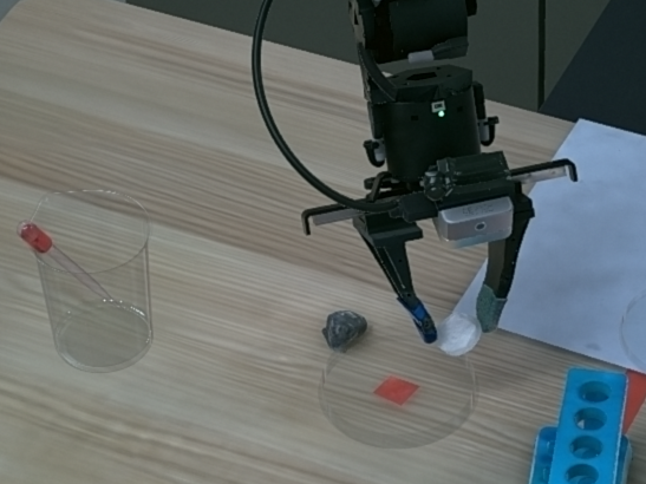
Tell me how far it is between the surface at (595, 236) and the clear beaker @ (121, 331). Tell me briefly.
Close to 0.3 m.

So how far is the surface at (148, 70) from the surface at (373, 227)? Tell me briefly.
roughly 0.4 m

Has the clear beaker @ (121, 331) got more than 2.5 m of space between it and the camera?
No

Please tell me whether the surface at (148, 70) or the surface at (373, 227) is farther from the camera. Tell me briefly.
I'd go with the surface at (148, 70).

Camera distance of the surface at (582, 341)? Tell me briefly.
It's about 2.0 m away.

What's the distance to the surface at (346, 331) from the camera position? Tell me briefly.
The depth is 2.0 m.

Say the depth of the surface at (555, 176). Tell me briefly.
About 1.9 m.

Determine the distance from the surface at (265, 347) to the surface at (555, 176). Tell me briefly.
Estimated: 0.2 m.

